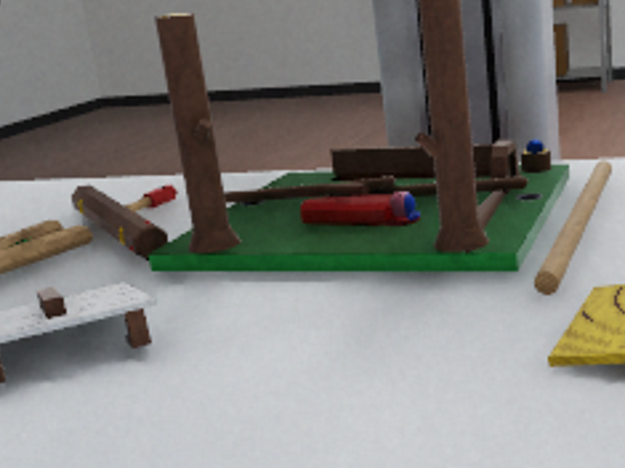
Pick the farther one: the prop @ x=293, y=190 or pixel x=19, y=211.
Pixel x=19, y=211
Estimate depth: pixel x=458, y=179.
55.4 cm
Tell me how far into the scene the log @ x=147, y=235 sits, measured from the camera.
67.5 cm
